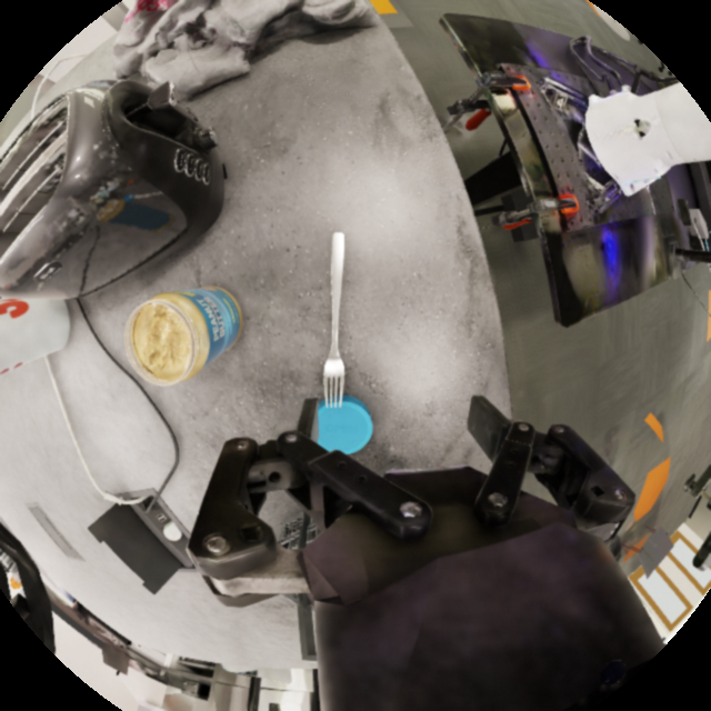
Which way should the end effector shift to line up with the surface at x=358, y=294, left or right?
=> Hmm, left.
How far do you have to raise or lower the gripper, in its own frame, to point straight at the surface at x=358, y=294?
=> You'd move 5.0 cm up.
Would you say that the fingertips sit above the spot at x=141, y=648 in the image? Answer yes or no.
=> Yes.
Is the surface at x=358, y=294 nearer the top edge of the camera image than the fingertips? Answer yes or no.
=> Yes.
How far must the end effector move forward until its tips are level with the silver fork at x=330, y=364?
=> 15.3 cm along the approach axis.
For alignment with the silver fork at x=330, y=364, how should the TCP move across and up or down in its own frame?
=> Move 4.3 cm left and 2.6 cm down.
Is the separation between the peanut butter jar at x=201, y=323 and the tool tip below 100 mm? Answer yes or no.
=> No.
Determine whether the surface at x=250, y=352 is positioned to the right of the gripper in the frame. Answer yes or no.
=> No.
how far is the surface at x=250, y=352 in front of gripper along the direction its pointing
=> 15.5 cm in the pointing direction.
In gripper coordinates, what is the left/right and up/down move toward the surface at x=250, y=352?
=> Go 13.3 cm left and 1.1 cm down.
